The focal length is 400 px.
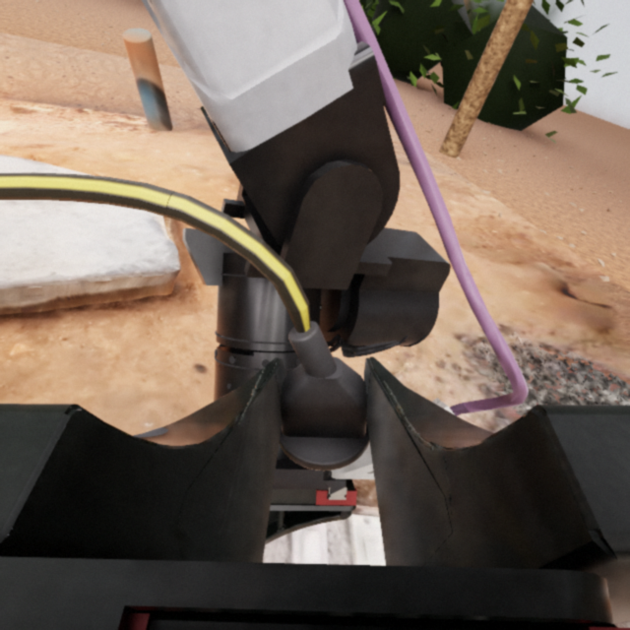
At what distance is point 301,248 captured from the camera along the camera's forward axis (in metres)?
0.16

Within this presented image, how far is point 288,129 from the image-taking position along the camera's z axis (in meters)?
0.14

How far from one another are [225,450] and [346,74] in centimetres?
12.0

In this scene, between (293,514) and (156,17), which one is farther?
(293,514)

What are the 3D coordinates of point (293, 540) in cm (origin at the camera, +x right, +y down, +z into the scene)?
(-1.5, 16.0, 28.7)

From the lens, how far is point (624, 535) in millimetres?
25

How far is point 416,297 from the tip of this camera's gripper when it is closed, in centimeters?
11.4

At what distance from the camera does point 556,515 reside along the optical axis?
2.9cm

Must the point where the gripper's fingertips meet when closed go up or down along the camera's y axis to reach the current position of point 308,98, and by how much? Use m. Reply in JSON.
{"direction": "up", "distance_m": 0.084}

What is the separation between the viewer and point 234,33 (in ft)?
0.38

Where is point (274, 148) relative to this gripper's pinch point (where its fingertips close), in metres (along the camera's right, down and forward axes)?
(-0.017, -0.071, -0.003)

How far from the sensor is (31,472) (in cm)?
3.0

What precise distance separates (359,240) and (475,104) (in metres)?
1.82

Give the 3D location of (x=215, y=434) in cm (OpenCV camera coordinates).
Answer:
(-1.8, 2.1, 7.2)

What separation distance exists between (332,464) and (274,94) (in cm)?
12.0

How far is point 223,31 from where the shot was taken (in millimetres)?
116

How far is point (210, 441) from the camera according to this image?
0.07 metres

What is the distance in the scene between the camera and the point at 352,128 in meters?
0.14

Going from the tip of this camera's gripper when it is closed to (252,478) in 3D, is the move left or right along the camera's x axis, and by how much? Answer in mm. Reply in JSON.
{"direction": "left", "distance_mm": 18}

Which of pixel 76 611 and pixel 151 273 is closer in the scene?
pixel 76 611

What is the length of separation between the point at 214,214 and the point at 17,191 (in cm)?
5.3

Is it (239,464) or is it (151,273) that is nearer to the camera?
(239,464)

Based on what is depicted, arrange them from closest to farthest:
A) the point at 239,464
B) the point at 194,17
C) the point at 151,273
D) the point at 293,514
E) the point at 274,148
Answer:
the point at 239,464 → the point at 194,17 → the point at 274,148 → the point at 293,514 → the point at 151,273

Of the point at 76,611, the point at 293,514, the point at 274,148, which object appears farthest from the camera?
the point at 293,514

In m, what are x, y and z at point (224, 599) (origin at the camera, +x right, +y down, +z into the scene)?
(-0.005, 0.017, 0.024)

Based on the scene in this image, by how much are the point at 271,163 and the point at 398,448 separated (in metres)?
0.10
